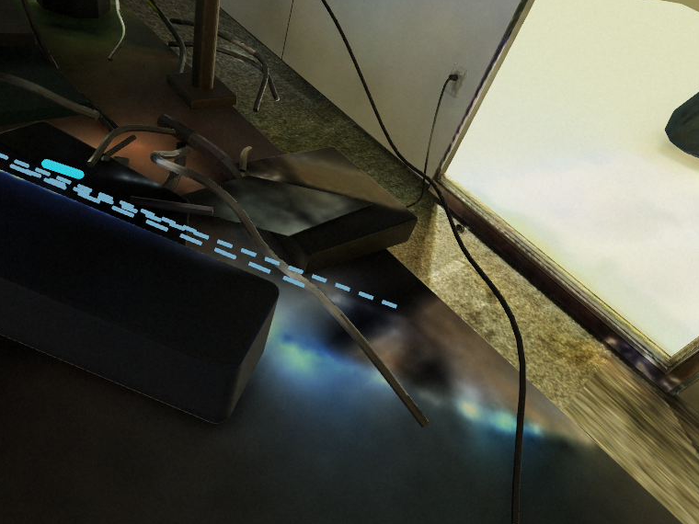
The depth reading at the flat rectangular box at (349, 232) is 38.5 cm.
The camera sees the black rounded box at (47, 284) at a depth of 23.0 cm.
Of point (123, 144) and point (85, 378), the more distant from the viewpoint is point (123, 144).
